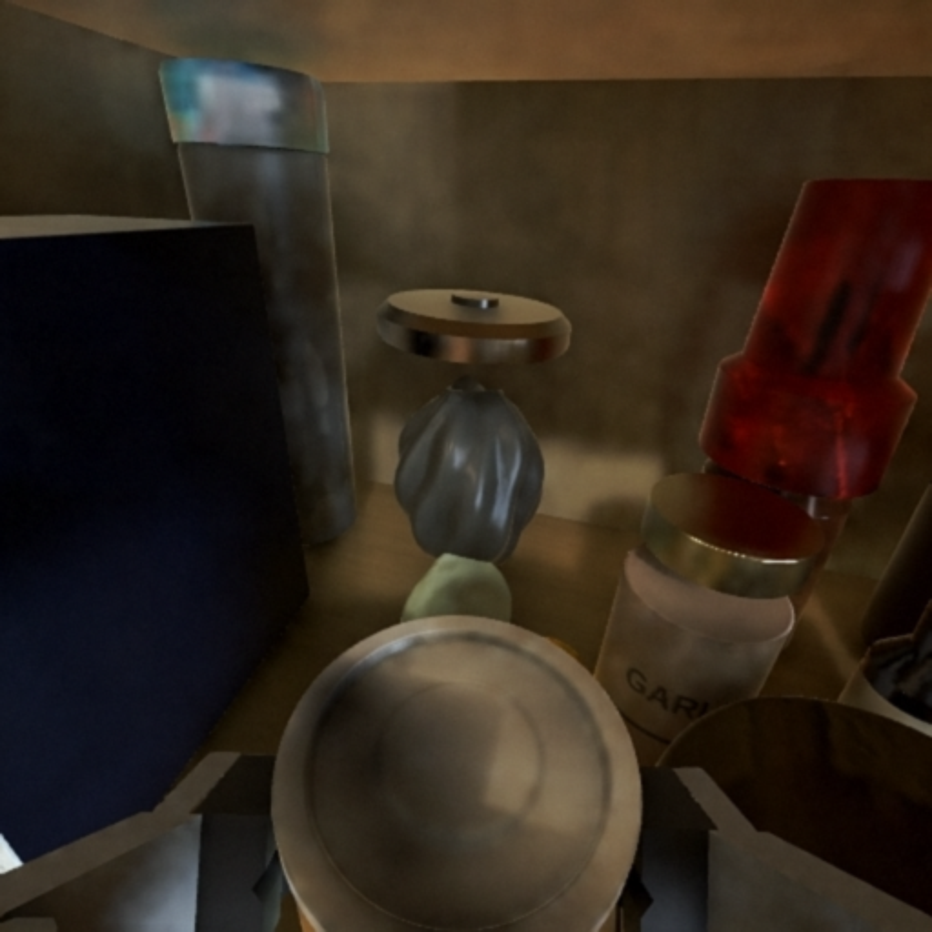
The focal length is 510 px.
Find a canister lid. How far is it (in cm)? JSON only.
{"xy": [410, 324], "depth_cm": 18.4}
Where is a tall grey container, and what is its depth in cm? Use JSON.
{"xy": [226, 99], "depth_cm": 18.7}
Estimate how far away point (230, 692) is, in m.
0.192
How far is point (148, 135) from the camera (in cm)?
21.7
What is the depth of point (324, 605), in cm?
24.4
